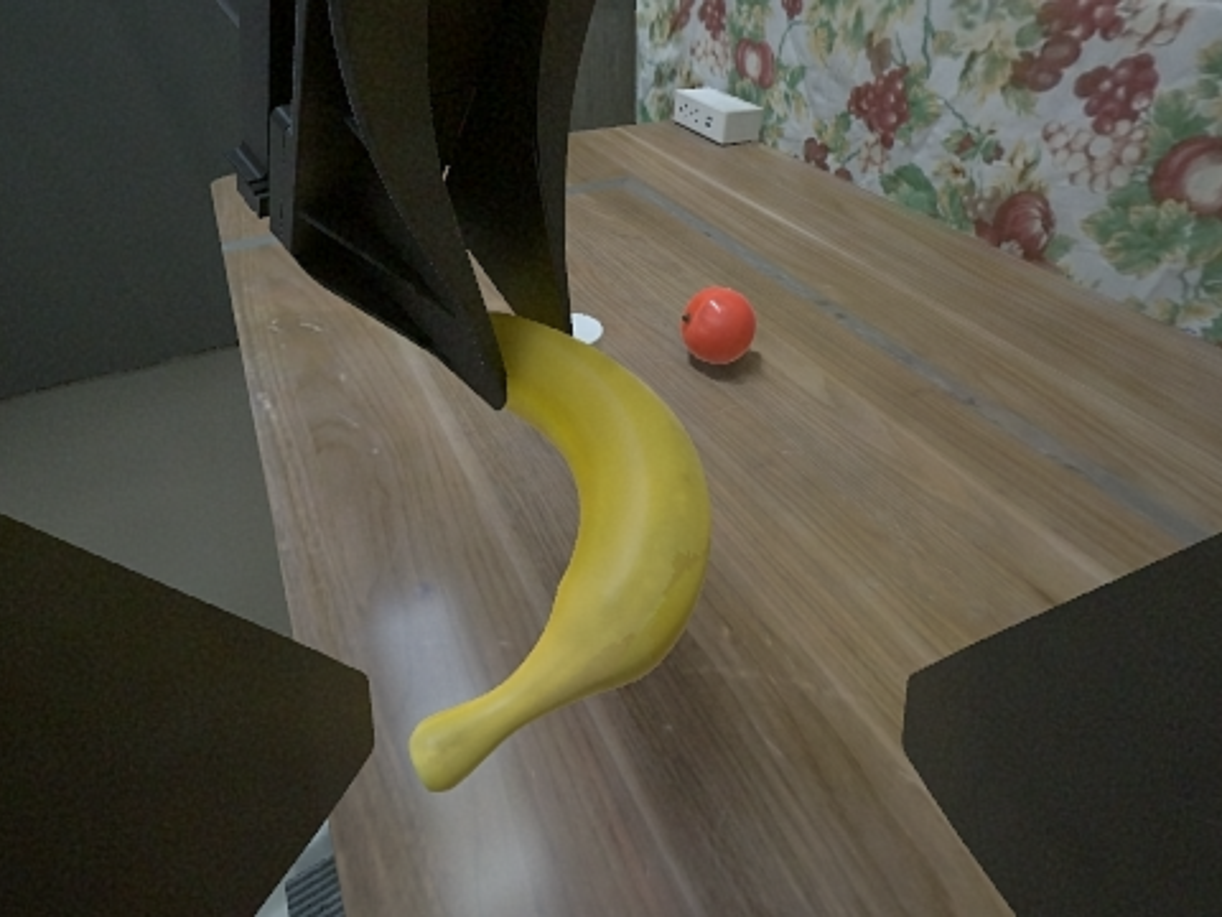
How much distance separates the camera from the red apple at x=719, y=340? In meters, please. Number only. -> 0.419
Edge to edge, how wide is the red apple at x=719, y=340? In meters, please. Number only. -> 0.055
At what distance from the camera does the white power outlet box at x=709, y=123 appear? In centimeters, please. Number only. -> 86.2
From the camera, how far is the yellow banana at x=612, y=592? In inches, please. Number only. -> 5.0
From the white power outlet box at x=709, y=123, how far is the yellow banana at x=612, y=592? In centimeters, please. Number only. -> 91.6
